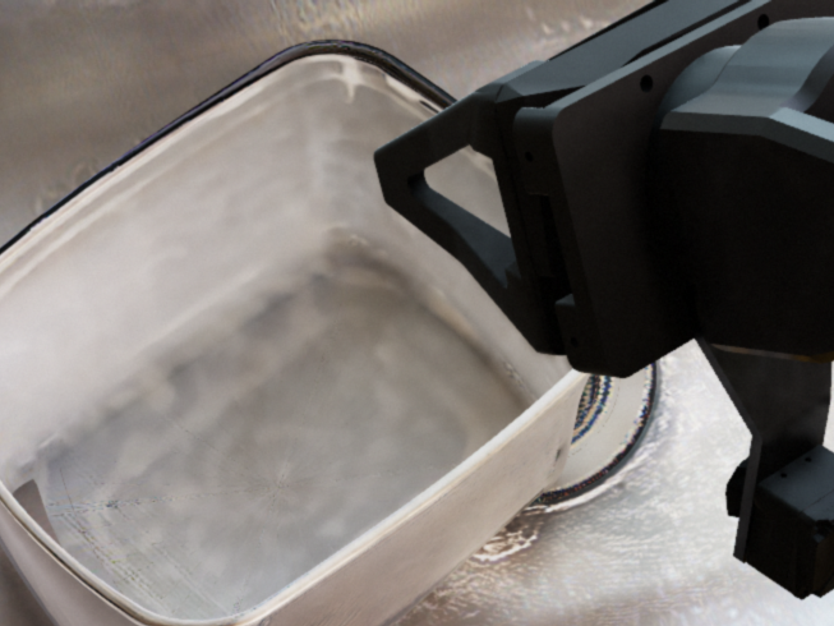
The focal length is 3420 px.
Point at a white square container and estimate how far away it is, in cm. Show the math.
Position in the image: (318, 431)
Opposite edges: (112, 162), (423, 598)
Size in pixels = √((423 − 112)² + (598 − 162)²) = 536 px
Actual size ≈ 16.0 cm
Depth = focal length × actual size / size in pixels = 3420 × 16.0 / 536 = 102.1 cm
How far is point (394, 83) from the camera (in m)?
0.990
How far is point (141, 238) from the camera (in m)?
1.012
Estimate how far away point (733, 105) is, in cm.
73.5
